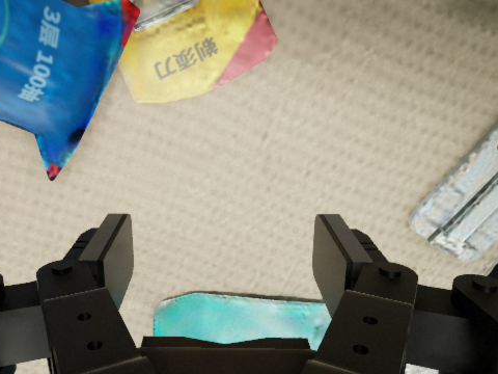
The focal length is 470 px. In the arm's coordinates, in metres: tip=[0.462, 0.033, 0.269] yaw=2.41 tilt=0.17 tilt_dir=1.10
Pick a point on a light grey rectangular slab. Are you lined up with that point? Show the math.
Light grey rectangular slab: pixel (460, 202)
Going straight down, the gripper lands at: (208, 95)
Offset right in the picture ≈ 0.178 m
Offset up in the picture ≈ -0.078 m
Picture right, in the arm's axes = (cos(yaw), sin(yaw)) = (cos(2.41), sin(2.41)) = (-0.744, 0.668)
Picture up, in the arm's axes = (-sin(yaw), cos(yaw)) = (-0.668, -0.744)
Move = offset right × picture right + offset up × picture up = 0.178 × (-0.744, 0.668) + (-0.078) × (-0.668, -0.744) = (-0.080, 0.177) m
New position = tip + move = (0.462, 0.033) + (-0.080, 0.177) = (0.382, 0.210) m
Length of the move = √((-0.080)² + 0.177²) = 0.194 m
Lined up (within 0.02 m)? 0.194 ≥ 0.02, so no
